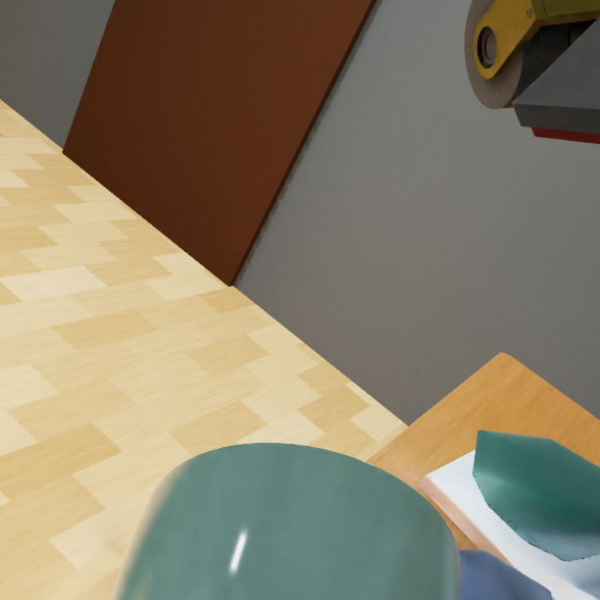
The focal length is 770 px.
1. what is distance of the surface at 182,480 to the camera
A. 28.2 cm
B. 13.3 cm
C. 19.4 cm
B.
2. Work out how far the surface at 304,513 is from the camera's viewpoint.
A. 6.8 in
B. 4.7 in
B.
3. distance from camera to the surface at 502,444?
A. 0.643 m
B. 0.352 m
A.
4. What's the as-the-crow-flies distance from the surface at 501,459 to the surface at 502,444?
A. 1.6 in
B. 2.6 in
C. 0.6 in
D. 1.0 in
D.
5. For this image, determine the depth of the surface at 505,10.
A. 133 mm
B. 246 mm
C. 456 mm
C.
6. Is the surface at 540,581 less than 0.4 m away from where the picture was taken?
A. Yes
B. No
B.
